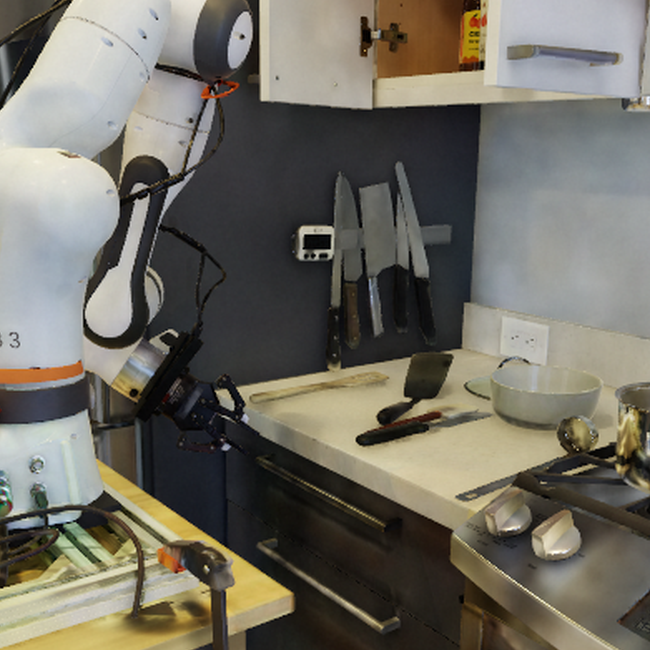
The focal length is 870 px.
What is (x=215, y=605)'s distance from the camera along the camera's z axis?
2.608ft

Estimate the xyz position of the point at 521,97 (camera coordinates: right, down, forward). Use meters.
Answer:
(0.305, -0.352, 1.379)

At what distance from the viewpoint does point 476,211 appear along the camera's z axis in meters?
1.890

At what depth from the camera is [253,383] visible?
64.24 inches

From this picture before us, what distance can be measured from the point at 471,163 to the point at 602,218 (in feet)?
1.104

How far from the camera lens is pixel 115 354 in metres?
1.273

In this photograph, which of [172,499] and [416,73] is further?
[416,73]

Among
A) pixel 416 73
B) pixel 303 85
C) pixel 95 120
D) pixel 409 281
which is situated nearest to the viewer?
pixel 95 120

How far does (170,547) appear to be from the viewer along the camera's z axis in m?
0.831

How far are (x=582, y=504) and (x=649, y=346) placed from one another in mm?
666

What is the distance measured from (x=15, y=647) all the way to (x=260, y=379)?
0.908 meters

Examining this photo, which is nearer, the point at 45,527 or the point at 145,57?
the point at 45,527

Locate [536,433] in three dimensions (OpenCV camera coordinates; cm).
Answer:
(33.0, 17.0, 135.5)

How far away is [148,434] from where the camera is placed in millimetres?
1525

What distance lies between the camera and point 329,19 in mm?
1520

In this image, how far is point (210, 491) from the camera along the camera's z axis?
63.70 inches

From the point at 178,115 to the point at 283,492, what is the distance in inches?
24.95
